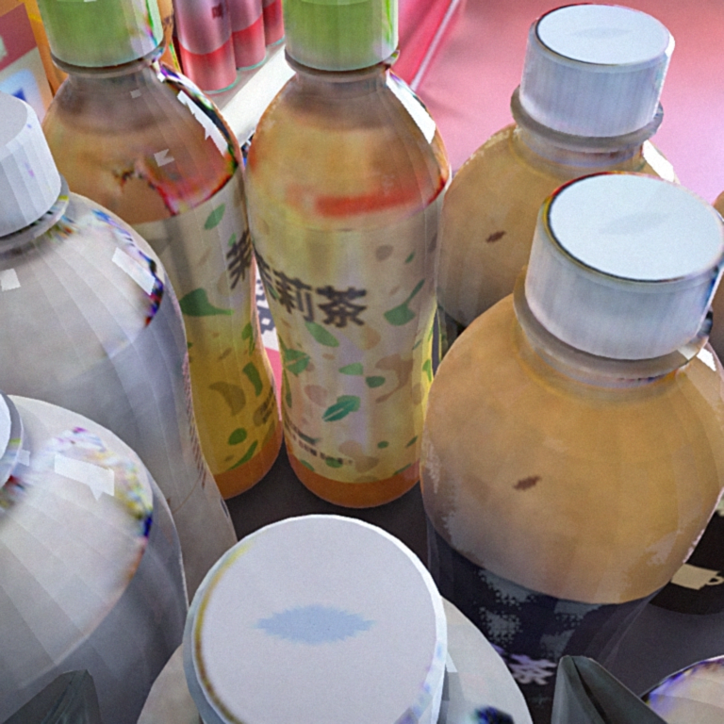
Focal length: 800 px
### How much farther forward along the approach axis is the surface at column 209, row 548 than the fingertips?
about 15.6 centimetres

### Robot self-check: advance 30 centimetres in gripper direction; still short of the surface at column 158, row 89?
no

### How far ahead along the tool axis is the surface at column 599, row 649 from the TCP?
about 8.9 centimetres

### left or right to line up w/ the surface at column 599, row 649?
right

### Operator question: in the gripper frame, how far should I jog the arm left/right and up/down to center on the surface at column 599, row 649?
right 6.9 centimetres; down 7.4 centimetres

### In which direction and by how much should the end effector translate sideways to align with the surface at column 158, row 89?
left 4.6 centimetres

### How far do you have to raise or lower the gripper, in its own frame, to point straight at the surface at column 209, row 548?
down 8.8 centimetres

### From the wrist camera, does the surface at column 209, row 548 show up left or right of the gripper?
left

